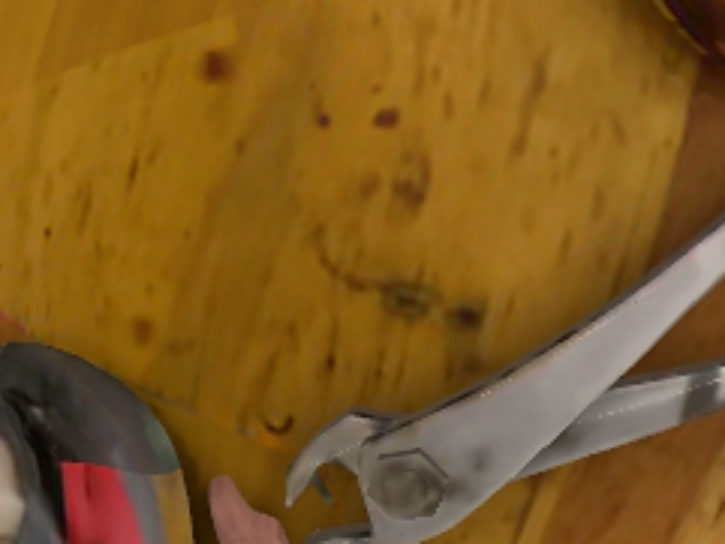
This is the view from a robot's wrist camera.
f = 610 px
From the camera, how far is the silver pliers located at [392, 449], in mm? 109 mm, roughly.
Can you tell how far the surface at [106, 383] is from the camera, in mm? Depth: 123 mm.
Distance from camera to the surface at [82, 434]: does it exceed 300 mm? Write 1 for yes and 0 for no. 0
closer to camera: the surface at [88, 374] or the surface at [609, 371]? Going with the surface at [609, 371].
